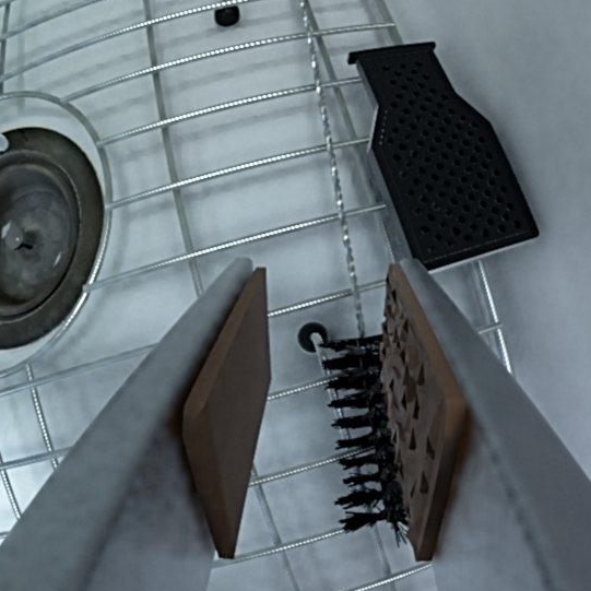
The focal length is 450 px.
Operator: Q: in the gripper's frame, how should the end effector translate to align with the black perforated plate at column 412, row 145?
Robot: right: 31 millimeters, then up: 33 millimeters
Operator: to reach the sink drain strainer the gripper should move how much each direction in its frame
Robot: left: 157 millimeters, then up: 10 millimeters, then forward: 123 millimeters
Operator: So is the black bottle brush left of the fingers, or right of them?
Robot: right
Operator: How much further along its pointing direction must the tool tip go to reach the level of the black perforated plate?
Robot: 85 millimeters
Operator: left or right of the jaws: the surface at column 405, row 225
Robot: right
